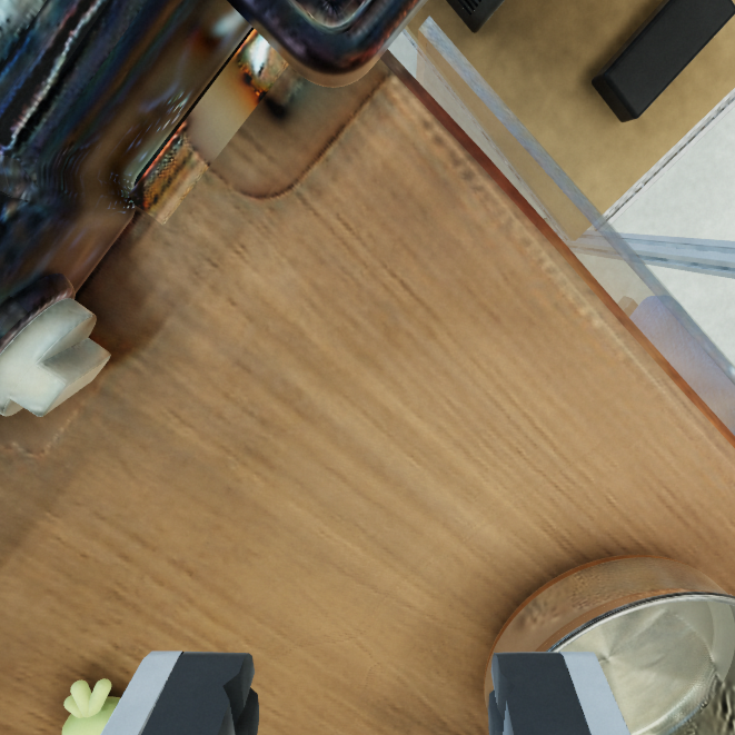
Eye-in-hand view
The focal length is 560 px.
Robot, how far forward along the gripper's pointing direction is pixel (339, 241) from your fingertips? -> 0.077 meters
How far must the end effector move forward until its tips are level with pixel (259, 306)? -> 0.074 meters
Follow the gripper's pointing line: does it get within 0.04 meters of pixel (339, 241)? Yes or no? -> No
In which lateral direction, left or right, does pixel (259, 306) sit relative to the gripper? -> Left
